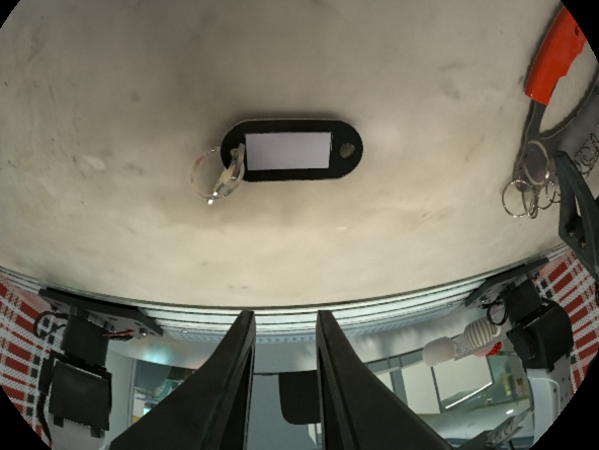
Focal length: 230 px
Prompt: The keyring @ (544, 171) — left of the gripper or not? Return a boolean.
Response: false

Prompt: How far is the keys @ (267, 159) from my fingertips? (in inches) Leave out the unit.
Response: 2.6

Prompt: Is the spot at (317, 165) positioned less than 1 in from the arm's fingertips? Return a boolean.
Response: false

Prompt: Distance between end-effector fingertips and the spot at (63, 150)? (in inches) Leave out the unit.
Response: 5.1

Prompt: How far does the spot at (534, 267) sit from the gripper fingertips? (in inches) Leave out the unit.
Response: 15.9

